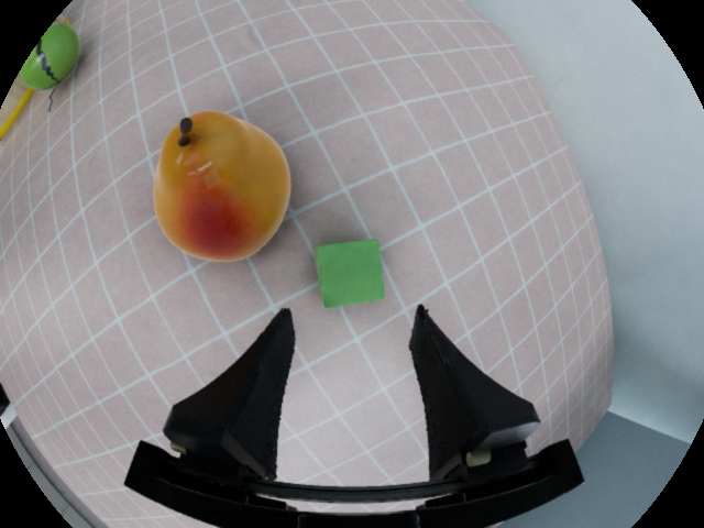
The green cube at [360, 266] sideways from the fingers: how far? 0.3 cm to the right
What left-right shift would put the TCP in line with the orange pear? 4.7 cm to the left
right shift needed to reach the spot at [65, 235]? No
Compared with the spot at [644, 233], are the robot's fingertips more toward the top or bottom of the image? Bottom
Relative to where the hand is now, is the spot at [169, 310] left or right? Left
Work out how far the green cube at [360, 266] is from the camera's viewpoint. 14.2 cm
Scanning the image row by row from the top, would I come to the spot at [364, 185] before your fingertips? Yes
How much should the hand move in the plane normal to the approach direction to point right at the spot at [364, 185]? 0.7 cm to the right, 4.2 cm up
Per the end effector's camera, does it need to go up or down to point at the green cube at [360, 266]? Up
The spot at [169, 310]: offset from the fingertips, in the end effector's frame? 12.5 cm to the left, 1.7 cm down, 2.2 cm forward
